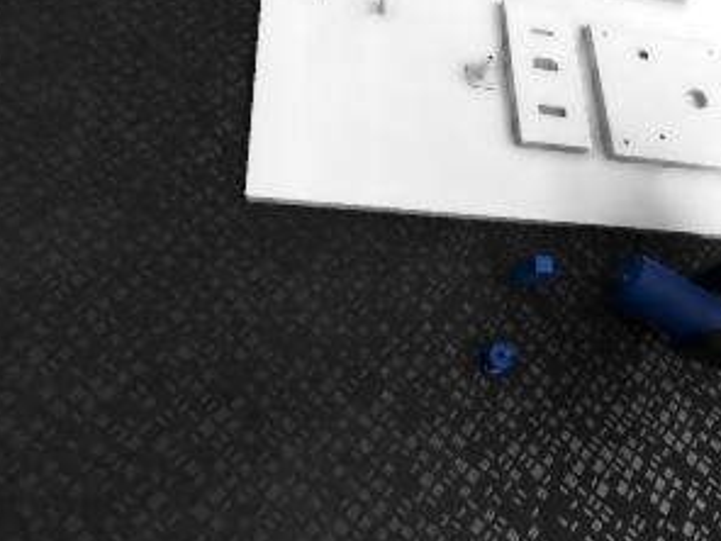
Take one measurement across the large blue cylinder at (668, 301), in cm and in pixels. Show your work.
Real size ≈ 3.3 cm
Edges: (654, 328), (683, 277)
Size in the image = √((683 − 654)² + (328 − 277)²) = 59 px
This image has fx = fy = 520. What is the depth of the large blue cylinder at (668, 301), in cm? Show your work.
Distance = focal length × real size ÷ size in the image = 520 × 3.3 ÷ 59 = 29.1 cm
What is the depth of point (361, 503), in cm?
24.6
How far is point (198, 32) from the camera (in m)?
0.313
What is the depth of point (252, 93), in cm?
30.7
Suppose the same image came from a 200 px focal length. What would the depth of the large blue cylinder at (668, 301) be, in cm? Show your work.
Distance = focal length × real size ÷ size in the image = 200 × 3.3 ÷ 59 = 11.2 cm
